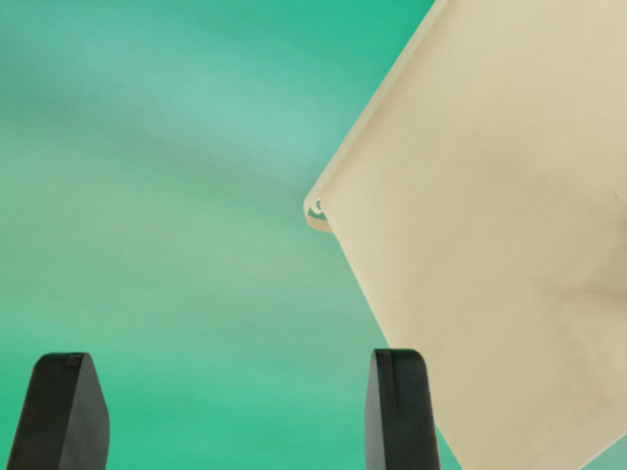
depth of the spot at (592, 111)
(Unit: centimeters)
16.6
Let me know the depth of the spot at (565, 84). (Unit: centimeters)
17.3
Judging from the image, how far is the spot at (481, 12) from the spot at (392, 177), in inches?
1.9
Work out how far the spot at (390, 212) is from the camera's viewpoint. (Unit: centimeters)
21.8
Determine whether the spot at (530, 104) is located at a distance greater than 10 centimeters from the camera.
Yep
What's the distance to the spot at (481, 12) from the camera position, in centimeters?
19.8
